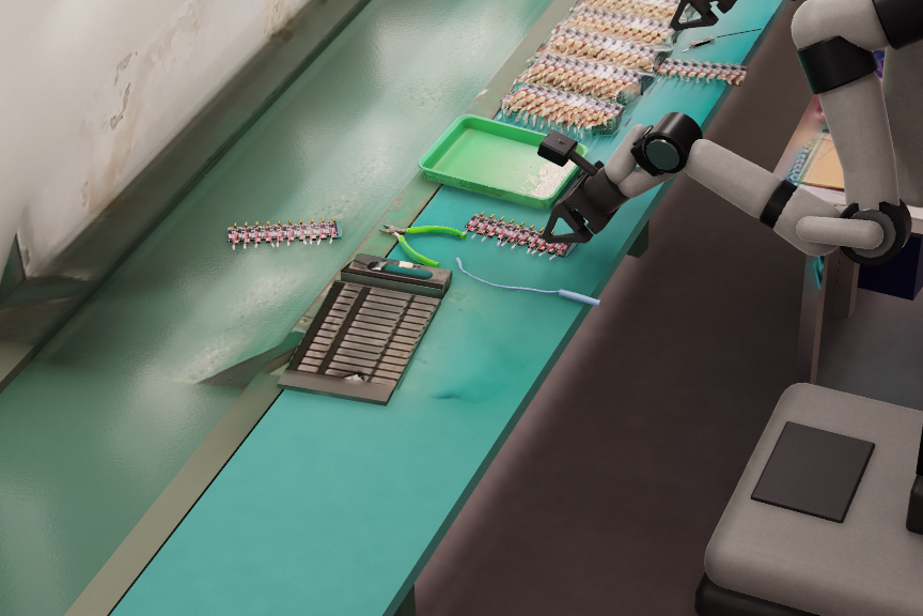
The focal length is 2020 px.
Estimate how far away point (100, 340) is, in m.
2.732
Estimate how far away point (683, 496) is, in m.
3.493
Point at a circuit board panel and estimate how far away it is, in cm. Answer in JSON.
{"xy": [528, 239], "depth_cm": 286.6}
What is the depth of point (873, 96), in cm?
253.5
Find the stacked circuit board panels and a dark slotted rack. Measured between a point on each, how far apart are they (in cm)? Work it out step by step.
Stacked circuit board panels: pixel (595, 76), depth ~ 314.5 cm
Dark slotted rack: pixel (353, 342), depth ~ 267.5 cm
Difference across the image ~ 53.7 cm
Depth difference = 314.5 - 267.5 = 47.0 cm
Straight-line distance = sqrt(difference across the image**2 + depth difference**2) = sqrt(53.7**2 + 47.0**2) = 71.4 cm
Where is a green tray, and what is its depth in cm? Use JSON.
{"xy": [486, 167], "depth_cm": 300.8}
